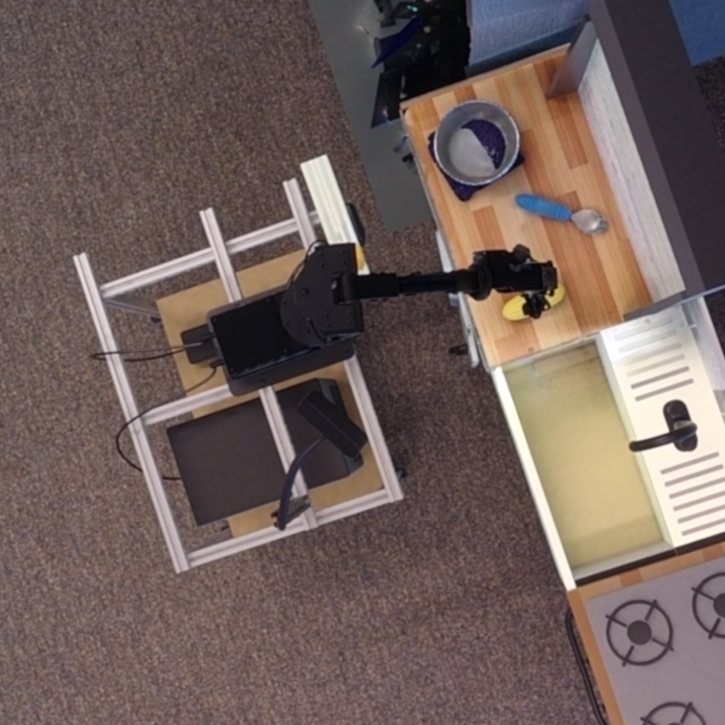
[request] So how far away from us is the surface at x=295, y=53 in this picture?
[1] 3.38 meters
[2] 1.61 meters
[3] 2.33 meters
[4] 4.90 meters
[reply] [3]
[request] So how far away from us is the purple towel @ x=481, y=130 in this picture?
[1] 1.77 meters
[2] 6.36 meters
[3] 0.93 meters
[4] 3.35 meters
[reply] [1]
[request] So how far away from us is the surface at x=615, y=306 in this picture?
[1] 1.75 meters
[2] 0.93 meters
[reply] [1]
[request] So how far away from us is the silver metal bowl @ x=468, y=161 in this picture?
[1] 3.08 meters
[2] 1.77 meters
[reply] [2]
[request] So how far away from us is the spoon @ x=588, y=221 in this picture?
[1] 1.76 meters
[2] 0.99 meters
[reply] [1]
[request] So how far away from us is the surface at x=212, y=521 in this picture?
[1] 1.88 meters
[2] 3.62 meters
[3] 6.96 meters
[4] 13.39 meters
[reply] [1]
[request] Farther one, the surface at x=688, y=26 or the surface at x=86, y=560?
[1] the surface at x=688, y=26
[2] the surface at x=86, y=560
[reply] [2]
